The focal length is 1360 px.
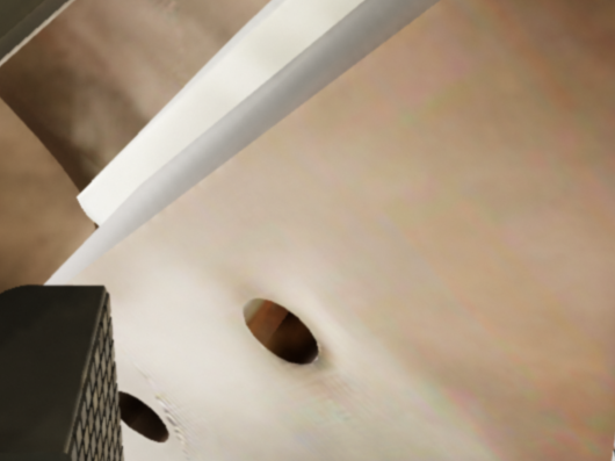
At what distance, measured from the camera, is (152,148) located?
0.592ft

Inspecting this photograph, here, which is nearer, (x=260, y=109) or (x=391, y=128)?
(x=391, y=128)

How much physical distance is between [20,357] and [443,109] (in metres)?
0.033

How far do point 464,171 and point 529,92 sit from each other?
1.1cm

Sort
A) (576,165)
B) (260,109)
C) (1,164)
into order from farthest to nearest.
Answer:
1. (1,164)
2. (260,109)
3. (576,165)

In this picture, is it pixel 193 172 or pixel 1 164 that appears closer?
pixel 193 172

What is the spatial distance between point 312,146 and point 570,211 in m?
0.022

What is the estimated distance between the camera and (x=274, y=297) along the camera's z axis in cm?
12.5

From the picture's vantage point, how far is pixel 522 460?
0.120 metres

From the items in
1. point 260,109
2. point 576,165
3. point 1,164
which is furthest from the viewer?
point 1,164

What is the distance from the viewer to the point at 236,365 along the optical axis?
0.455ft

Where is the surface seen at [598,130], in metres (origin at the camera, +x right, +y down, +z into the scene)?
(0.019, -0.006, 0.088)

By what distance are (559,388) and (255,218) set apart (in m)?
0.030

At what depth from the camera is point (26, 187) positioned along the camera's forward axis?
26.8 centimetres

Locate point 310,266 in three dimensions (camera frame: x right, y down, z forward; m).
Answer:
(0.000, 0.003, 0.118)

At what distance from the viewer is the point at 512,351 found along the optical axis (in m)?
0.110

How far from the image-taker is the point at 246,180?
0.377ft

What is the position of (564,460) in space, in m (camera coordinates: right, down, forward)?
(0.022, 0.020, 0.117)

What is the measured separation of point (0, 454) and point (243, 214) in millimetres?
44

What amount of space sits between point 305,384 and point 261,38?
4.2 centimetres

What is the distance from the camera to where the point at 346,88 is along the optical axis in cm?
9.9

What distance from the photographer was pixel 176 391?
0.496ft
